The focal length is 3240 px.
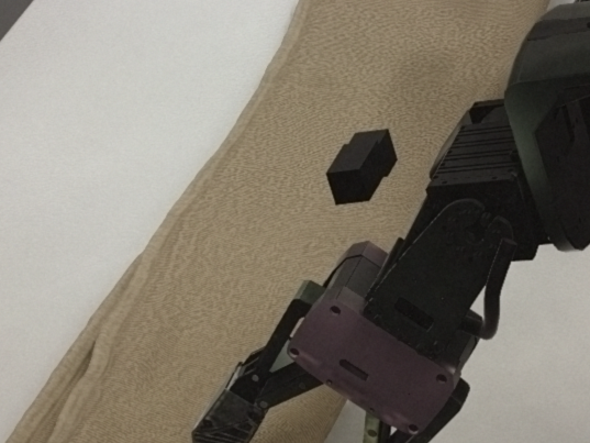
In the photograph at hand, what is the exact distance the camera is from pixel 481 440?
179.6 cm

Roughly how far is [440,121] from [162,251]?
0.772 ft

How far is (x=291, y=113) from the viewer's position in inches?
82.30

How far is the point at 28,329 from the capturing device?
1902mm

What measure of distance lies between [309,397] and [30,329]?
0.21 metres

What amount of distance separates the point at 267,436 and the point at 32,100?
1.557 feet

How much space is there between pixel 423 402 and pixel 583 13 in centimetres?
21.3

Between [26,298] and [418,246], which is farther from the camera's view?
[26,298]

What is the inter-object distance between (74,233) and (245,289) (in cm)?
13.7

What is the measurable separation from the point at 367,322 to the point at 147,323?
1.137ft

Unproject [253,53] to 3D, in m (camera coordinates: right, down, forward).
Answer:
(-0.028, -0.113, 2.186)

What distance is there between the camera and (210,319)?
188.2 cm

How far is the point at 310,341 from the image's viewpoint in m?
1.56

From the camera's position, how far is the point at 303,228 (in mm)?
1972

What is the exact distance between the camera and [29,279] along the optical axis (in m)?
1.95

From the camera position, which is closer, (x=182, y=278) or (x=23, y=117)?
(x=182, y=278)

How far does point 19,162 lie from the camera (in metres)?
2.07

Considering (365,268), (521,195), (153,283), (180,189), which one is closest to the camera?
(521,195)

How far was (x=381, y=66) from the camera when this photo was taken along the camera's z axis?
2.15 metres

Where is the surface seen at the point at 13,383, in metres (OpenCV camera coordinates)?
(-0.161, 0.092, 1.854)

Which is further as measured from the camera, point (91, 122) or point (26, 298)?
point (91, 122)

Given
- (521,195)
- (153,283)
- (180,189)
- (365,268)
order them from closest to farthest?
(521,195) < (365,268) < (153,283) < (180,189)

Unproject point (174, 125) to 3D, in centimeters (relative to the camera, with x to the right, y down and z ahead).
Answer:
(-7.8, -6.2, 210.4)
